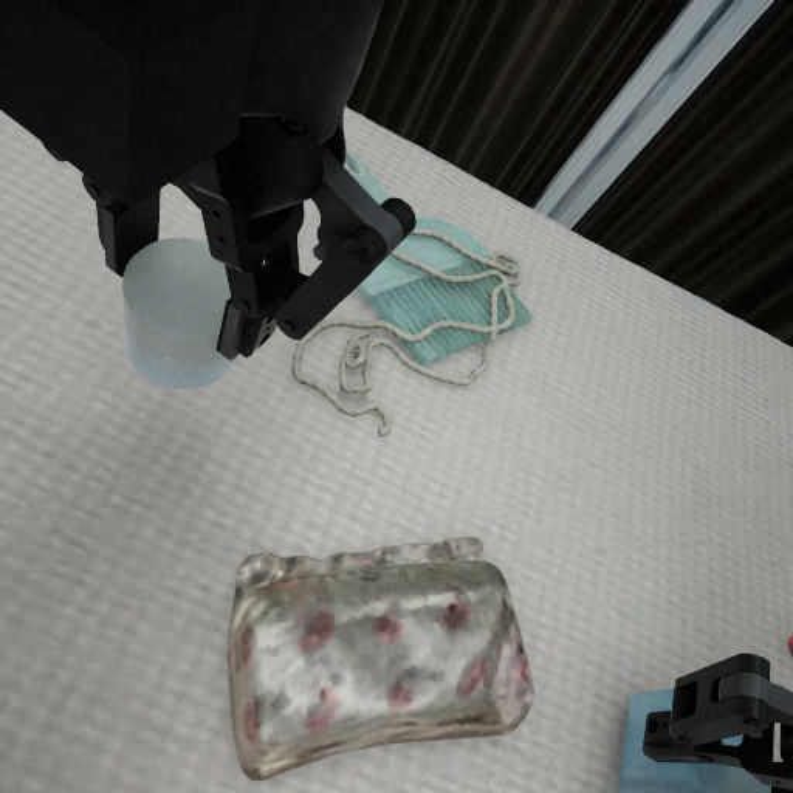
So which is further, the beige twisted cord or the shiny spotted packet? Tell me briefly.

It would be the beige twisted cord.

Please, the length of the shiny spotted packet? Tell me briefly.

Estimated 149 mm.

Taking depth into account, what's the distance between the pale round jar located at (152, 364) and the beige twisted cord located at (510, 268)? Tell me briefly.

My estimate is 306 mm.

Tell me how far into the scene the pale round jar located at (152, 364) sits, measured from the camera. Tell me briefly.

That's 261 mm.

